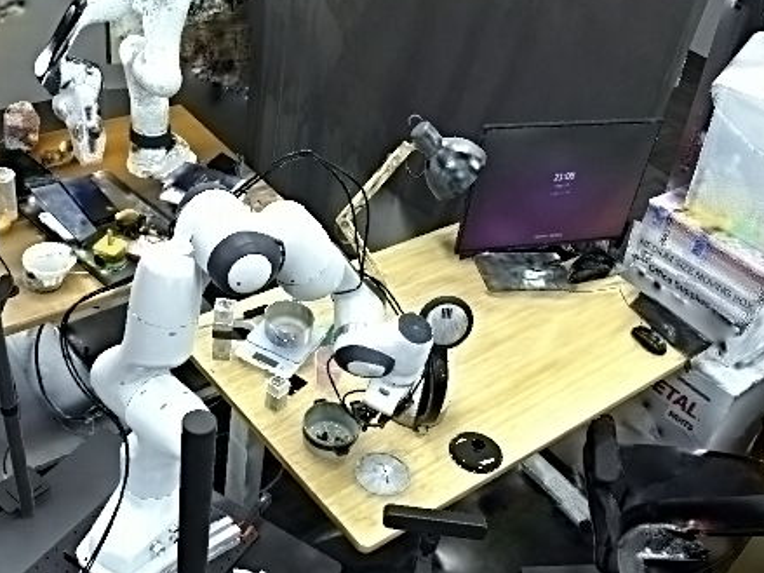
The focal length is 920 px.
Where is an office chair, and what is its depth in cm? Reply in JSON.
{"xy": [665, 514], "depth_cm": 204.6}
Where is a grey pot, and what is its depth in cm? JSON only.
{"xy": [336, 420], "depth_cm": 202.9}
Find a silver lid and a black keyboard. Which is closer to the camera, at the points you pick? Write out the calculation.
Silver lid: at (383, 465), depth ≈ 193.9 cm
Black keyboard: at (688, 345), depth ≈ 240.0 cm
Compare the depths: 193.9 < 240.0
Answer: silver lid
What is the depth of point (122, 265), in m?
2.45
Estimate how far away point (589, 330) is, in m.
2.43
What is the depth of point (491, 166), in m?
2.24
